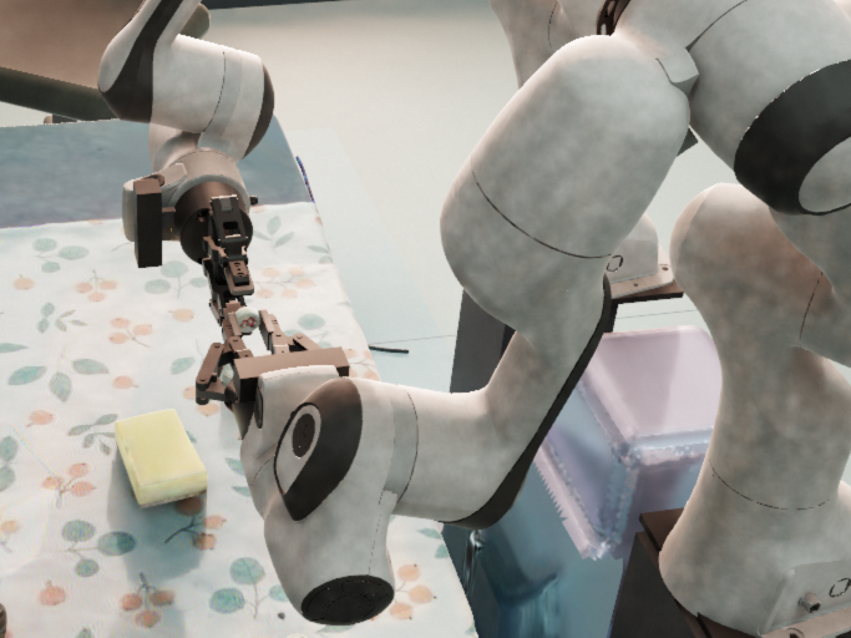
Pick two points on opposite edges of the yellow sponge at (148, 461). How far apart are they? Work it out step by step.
True size ~ 6.9 cm
Endpoints: (125, 470), (193, 445)
Size in the image = sqrt((193 - 125)**2 + (470 - 445)**2) = 72 px
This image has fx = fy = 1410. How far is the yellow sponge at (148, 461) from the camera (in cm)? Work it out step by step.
Depth = focal length * true size / size in the image = 1410 * 6.9 / 72 = 135.1 cm
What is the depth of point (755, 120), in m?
0.797
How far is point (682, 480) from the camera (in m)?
1.445
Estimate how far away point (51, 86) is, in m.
2.579
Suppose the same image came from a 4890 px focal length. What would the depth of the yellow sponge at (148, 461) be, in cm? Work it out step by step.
Depth = focal length * true size / size in the image = 4890 * 6.9 / 72 = 468.6 cm
